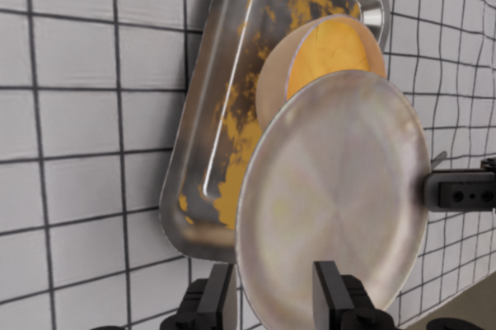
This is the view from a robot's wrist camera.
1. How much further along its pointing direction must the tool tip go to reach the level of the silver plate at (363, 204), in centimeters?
Close to 10.8 cm.
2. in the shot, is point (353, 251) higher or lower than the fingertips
Point (353, 251) is higher in the shot.
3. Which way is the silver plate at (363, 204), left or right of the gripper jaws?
Right!
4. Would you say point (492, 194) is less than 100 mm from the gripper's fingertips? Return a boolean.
false
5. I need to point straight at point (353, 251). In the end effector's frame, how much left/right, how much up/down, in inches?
Move the gripper 1.8 in right and 0.8 in down.
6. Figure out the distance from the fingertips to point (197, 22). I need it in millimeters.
Close to 221 mm.
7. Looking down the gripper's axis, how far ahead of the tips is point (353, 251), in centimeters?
10.4 cm or so.
